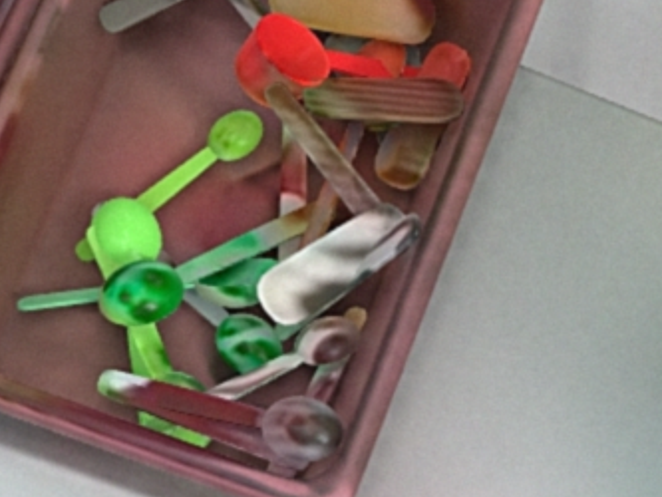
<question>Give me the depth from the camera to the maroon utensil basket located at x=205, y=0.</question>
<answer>Its depth is about 1.81 metres.</answer>
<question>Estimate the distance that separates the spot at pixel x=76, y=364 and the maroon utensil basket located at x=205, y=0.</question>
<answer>It's about 0.22 metres.</answer>
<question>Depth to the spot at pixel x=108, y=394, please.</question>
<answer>Somewhere near 1.66 metres.</answer>
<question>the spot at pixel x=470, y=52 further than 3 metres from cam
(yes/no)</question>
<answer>no</answer>
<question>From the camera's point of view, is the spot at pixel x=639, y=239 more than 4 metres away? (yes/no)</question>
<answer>no</answer>
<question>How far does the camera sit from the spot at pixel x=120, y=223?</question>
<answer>Its depth is about 1.74 metres.</answer>
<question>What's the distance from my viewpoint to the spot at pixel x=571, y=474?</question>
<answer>Approximately 1.73 metres.</answer>
